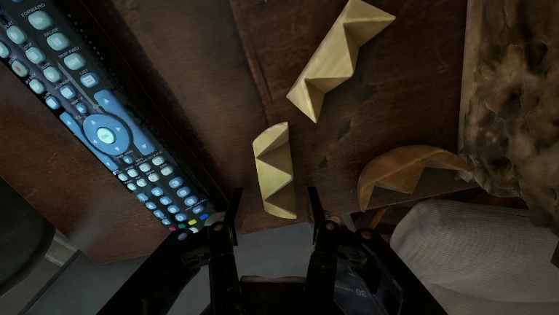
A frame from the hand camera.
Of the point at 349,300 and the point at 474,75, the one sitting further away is the point at 349,300.
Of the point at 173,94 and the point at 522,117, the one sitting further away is the point at 173,94.
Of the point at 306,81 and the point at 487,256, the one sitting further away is the point at 487,256.
